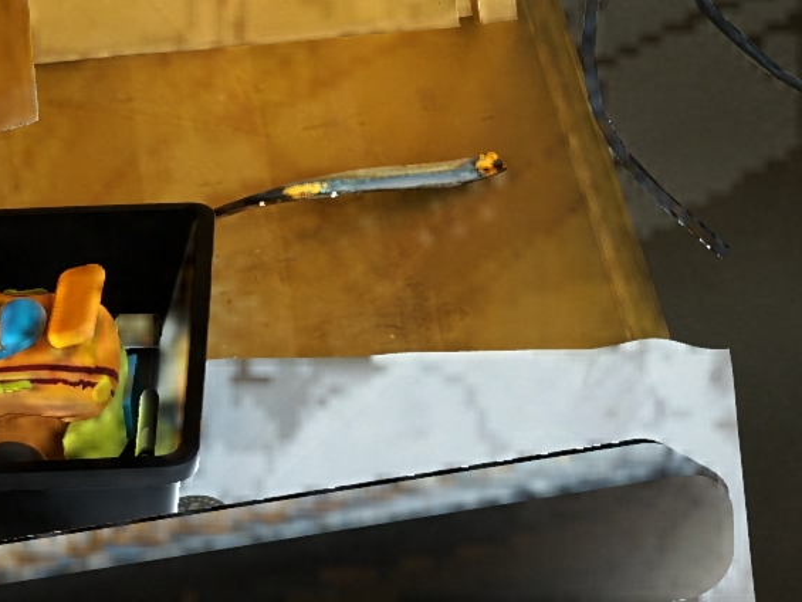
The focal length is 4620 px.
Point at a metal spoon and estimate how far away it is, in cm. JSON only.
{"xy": [398, 179], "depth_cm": 177.6}
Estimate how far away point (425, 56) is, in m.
1.874
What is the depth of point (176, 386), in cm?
160.0
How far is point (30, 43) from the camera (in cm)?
152.4
